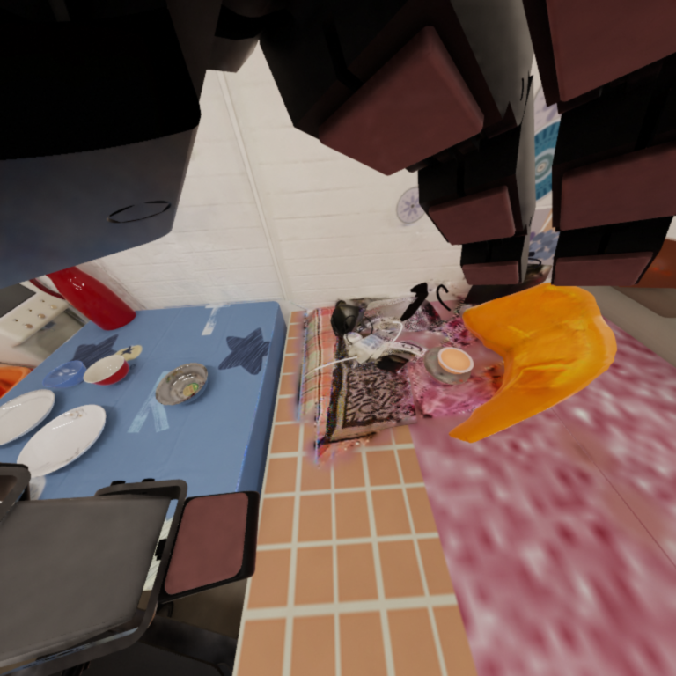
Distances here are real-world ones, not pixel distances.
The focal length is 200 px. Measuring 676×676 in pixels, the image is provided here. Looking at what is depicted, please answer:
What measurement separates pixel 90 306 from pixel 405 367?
1193 millimetres

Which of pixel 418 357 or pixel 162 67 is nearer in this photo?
pixel 162 67

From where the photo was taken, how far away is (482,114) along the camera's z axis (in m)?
0.040

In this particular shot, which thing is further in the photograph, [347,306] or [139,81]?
[347,306]

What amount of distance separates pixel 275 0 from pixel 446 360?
0.768 meters

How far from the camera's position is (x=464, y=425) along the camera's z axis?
0.511 meters

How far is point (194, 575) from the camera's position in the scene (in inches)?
2.37

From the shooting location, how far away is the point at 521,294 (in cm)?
70.0

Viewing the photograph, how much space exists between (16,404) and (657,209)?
1.211 metres

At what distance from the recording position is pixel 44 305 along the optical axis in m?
0.790

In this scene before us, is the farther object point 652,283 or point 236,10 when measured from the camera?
point 652,283

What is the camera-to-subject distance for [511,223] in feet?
0.243

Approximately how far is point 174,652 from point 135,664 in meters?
0.093

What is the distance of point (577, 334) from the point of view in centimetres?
57.7

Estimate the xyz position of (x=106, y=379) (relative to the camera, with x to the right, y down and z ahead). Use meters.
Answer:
(-0.707, 0.128, 0.617)

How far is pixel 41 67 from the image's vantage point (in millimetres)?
9

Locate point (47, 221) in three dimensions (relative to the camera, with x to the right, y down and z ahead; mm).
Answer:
(-21, -8, 15)
